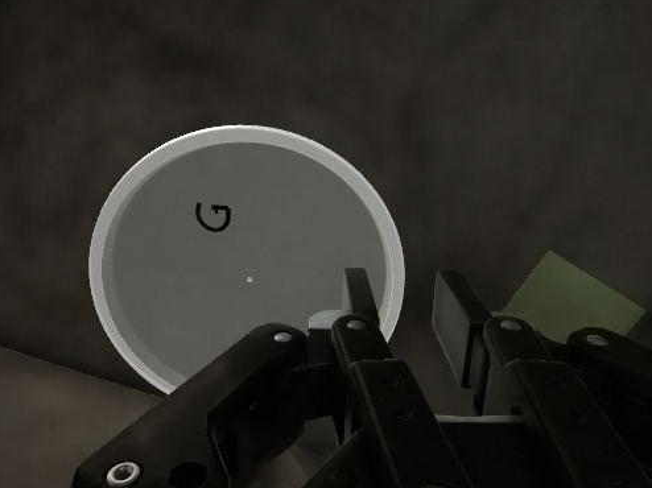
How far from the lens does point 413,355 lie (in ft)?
0.67

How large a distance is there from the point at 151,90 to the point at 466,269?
0.428 ft

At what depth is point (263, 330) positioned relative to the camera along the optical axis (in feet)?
0.39

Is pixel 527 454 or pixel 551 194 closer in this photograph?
pixel 527 454

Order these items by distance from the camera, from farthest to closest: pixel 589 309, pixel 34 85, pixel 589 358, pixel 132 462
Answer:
pixel 589 309 > pixel 34 85 > pixel 589 358 > pixel 132 462

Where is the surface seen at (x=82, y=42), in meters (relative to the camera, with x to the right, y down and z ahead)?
(-0.079, -0.065, 0.160)

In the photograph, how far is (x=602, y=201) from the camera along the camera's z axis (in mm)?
185

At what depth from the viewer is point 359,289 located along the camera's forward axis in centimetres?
14.8

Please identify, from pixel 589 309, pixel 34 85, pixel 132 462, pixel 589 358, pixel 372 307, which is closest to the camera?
pixel 132 462

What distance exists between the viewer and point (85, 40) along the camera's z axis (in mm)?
160

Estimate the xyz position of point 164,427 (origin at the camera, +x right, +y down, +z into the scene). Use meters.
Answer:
(-0.028, 0.032, 0.085)

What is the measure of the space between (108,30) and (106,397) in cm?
13.5

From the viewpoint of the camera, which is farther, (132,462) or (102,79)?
(102,79)

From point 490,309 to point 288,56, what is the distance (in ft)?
0.40

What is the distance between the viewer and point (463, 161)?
0.18m

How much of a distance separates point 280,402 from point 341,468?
0.122 ft

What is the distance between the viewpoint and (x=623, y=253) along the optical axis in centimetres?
19.2

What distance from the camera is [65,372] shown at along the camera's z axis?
197 millimetres

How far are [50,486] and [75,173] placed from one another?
103 mm

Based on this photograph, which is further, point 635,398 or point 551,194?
point 551,194

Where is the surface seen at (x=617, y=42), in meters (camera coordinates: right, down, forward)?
(0.095, -0.066, 0.166)

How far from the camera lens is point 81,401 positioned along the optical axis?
0.19 metres

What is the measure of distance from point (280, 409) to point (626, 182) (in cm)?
14.9
